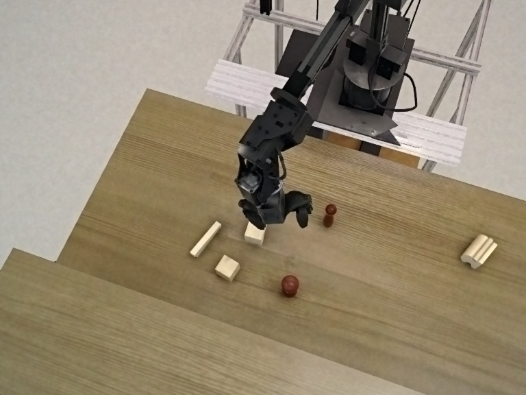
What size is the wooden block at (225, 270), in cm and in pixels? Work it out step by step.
Real span: about 3.5 cm
Endpoints: (222, 277), (233, 259)
Span in pixels = sqrt((233 - 222)^2 + (277 - 259)^2) = 21 px
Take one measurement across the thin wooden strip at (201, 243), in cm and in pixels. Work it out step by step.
Real span: about 6.9 cm
Endpoints: (192, 255), (219, 223)
Span in pixels = sqrt((219 - 192)^2 + (255 - 223)^2) = 42 px
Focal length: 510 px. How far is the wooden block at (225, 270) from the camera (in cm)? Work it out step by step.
Depth = focal length * real span / span in pixels = 510 * 3.5 / 21 = 85.0 cm
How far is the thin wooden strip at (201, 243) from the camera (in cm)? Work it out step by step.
Depth = focal length * real span / span in pixels = 510 * 6.9 / 42 = 83.8 cm
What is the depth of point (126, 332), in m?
0.687
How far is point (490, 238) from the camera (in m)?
0.831
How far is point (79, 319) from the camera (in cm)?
69.5
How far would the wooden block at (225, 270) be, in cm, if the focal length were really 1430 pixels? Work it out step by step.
Depth = focal length * real span / span in pixels = 1430 * 3.5 / 21 = 238.3 cm
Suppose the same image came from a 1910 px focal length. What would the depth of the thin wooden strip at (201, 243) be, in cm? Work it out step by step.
Depth = focal length * real span / span in pixels = 1910 * 6.9 / 42 = 313.8 cm
